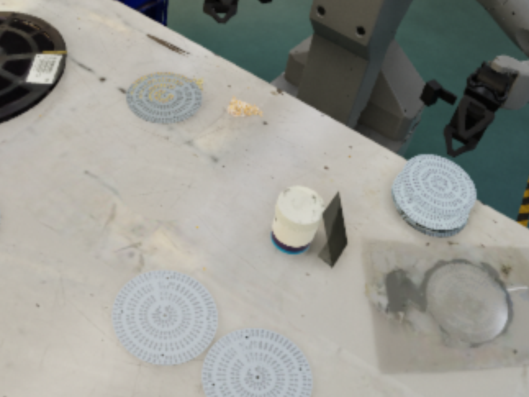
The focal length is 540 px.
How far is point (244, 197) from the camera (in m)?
0.758
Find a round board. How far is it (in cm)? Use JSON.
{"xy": [185, 338], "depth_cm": 58.2}
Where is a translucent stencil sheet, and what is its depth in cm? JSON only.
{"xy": [433, 282], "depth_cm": 72.3}
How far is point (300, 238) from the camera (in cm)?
67.9
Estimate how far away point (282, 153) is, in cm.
83.9
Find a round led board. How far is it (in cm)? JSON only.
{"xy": [180, 97], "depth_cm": 86.8}
